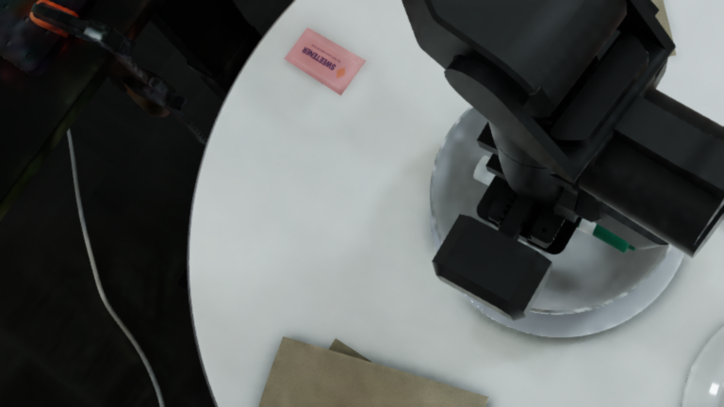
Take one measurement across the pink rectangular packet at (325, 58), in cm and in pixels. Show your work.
Real span ~ 3.6 cm
Edges: (313, 78), (335, 43)
Span in pixels = sqrt((335 - 313)**2 + (78 - 43)**2) = 41 px
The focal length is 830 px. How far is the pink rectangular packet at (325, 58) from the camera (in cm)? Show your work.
Depth = focal length * real span / span in pixels = 830 * 3.6 / 41 = 72.9 cm
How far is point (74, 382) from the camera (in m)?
1.437
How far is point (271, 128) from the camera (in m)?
0.700
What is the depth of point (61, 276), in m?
1.495
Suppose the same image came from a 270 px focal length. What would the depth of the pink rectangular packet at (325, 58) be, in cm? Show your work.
Depth = focal length * real span / span in pixels = 270 * 3.6 / 41 = 23.7 cm
